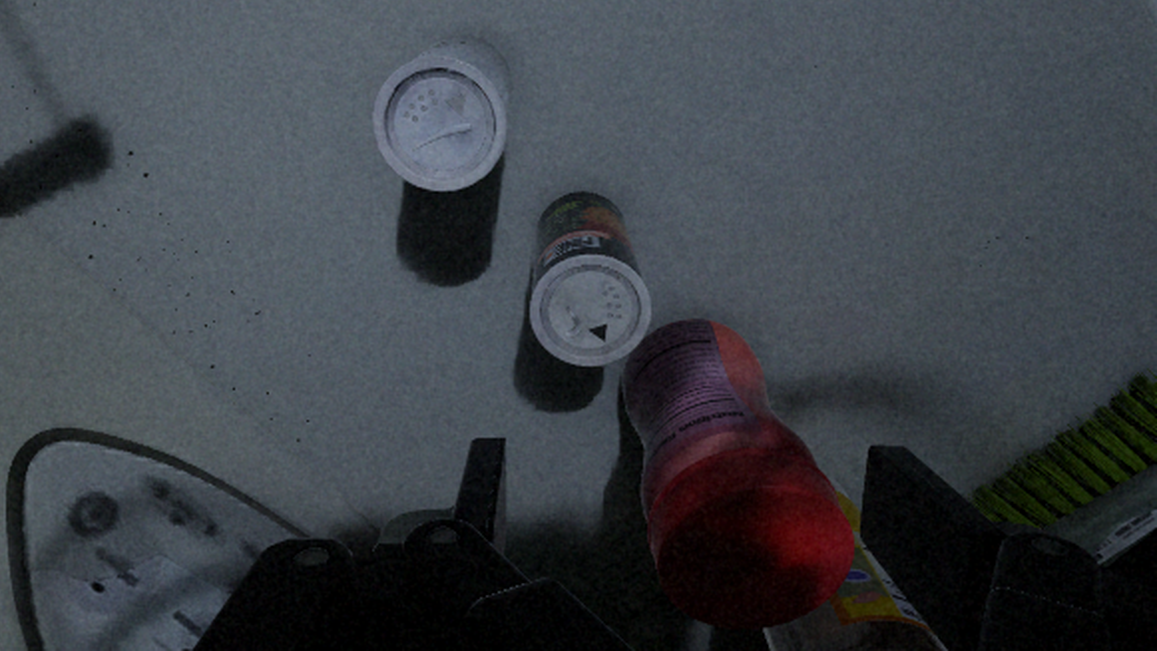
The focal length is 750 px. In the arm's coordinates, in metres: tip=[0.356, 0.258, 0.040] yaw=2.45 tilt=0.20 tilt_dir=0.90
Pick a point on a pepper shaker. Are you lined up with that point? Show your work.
Pepper shaker: pixel (604, 323)
Going straight down, the gripper lands at: (632, 283)
Offset right in the image ≈ -0.008 m
Offset up in the image ≈ -0.015 m
Image right, in the arm's axes = (cos(yaw), sin(yaw)) = (cos(2.45), sin(2.45)) = (-0.770, 0.638)
Image up, in the arm's axes = (-sin(yaw), cos(yaw)) = (-0.638, -0.770)
Move = offset right × image right + offset up × image up = -0.008 × (-0.770, 0.638) + (-0.015) × (-0.638, -0.770) = (0.016, 0.006) m
Goal = tip + move = (0.356, 0.258) + (0.016, 0.006) = (0.372, 0.264) m
Length of the move = √(0.016² + 0.006²) = 0.017 m
Lined up (within 0.02 m)? 0.017 < 0.02, so yes
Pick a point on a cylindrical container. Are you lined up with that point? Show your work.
Cylindrical container: pixel (453, 122)
Going straight down, the gripper lands at: (632, 283)
Offset right in the image ≈ -0.059 m
Offset up in the image ≈ 0.055 m
Image right, in the arm's axes = (cos(yaw), sin(yaw)) = (cos(2.45), sin(2.45)) = (-0.770, 0.638)
Image up, in the arm's axes = (-sin(yaw), cos(yaw)) = (-0.638, -0.770)
Move = offset right × image right + offset up × image up = -0.059 × (-0.770, 0.638) + 0.055 × (-0.638, -0.770) = (0.010, -0.080) m
Goal = tip + move = (0.356, 0.258) + (0.010, -0.080) = (0.366, 0.178) m
Length of the move = √(0.010² + (-0.080)²) = 0.081 m
Lined up (within 0.02 m)? 0.081 ≥ 0.02, so no
